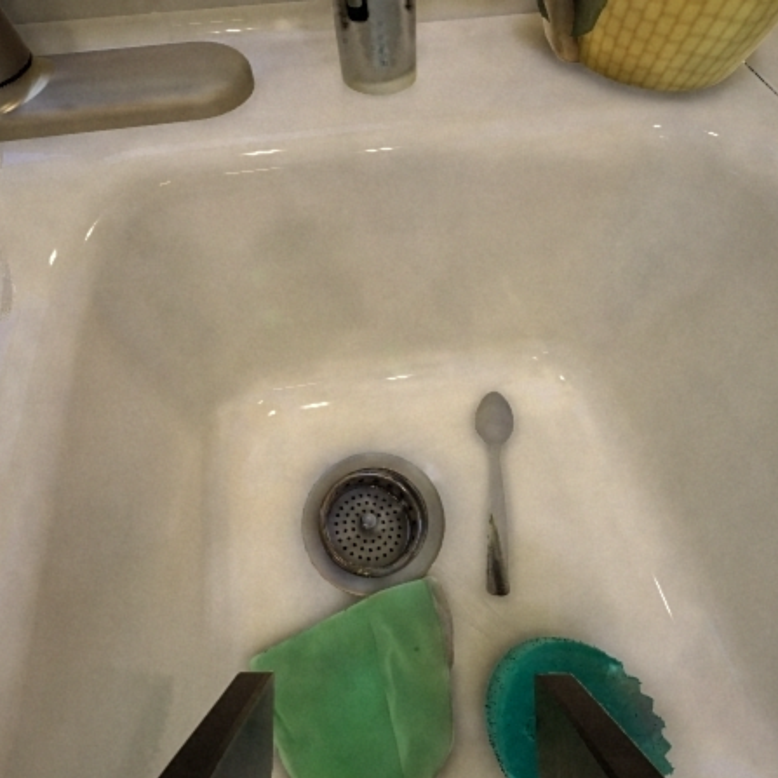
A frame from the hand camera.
Prompt: Is the sink strainer small enough across to fit a 20 cm opening? (yes/no)
Response: yes

Prompt: Which has the larger distance to the camera, the green cloth or the sink strainer?
Response: the sink strainer

Prompt: Quick one: depth of the metal spoon?
Response: 35.5 cm

